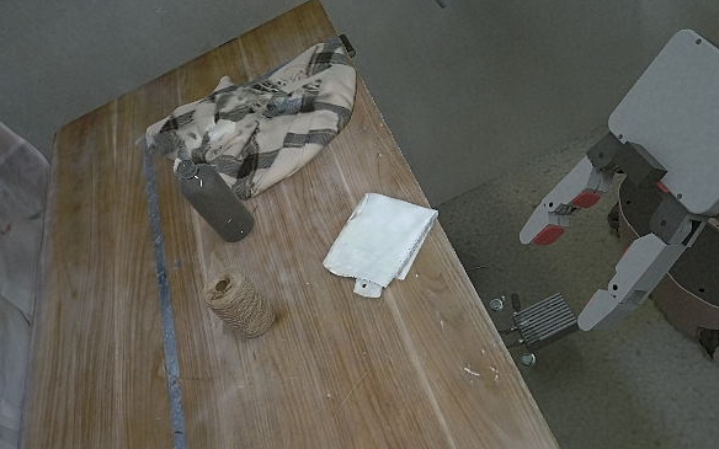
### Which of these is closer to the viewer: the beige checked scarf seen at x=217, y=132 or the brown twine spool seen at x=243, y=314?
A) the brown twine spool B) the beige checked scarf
A

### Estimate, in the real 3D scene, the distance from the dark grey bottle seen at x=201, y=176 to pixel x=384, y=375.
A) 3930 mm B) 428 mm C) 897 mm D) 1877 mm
B

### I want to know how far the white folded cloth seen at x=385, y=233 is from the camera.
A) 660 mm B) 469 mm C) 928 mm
C

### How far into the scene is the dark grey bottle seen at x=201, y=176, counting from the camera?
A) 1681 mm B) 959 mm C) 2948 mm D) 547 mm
B

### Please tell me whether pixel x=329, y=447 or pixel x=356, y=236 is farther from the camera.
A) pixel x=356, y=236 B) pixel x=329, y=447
A

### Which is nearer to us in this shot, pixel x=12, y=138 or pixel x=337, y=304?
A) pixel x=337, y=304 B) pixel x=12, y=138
A

